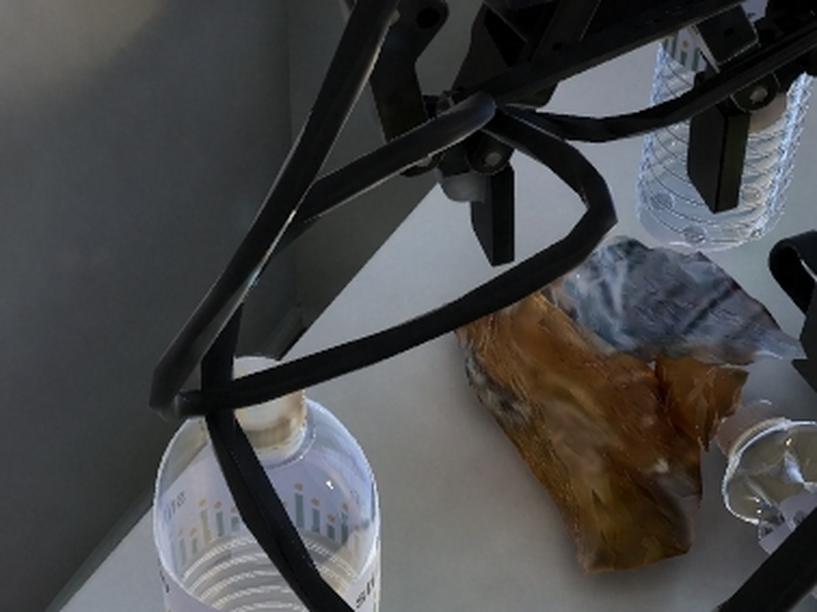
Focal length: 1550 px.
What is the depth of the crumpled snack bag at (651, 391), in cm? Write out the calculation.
Physical size ~ 10.9 cm
Endpoints: (529, 467), (773, 317)
Size in the image = sqrt((773 - 529)**2 + (467 - 317)**2) = 286 px
Distance = focal length * physical size / size in the image = 1550 * 10.9 / 286 = 59.1 cm
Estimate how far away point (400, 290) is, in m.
0.705
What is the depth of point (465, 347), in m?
0.660
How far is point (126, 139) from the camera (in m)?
1.309
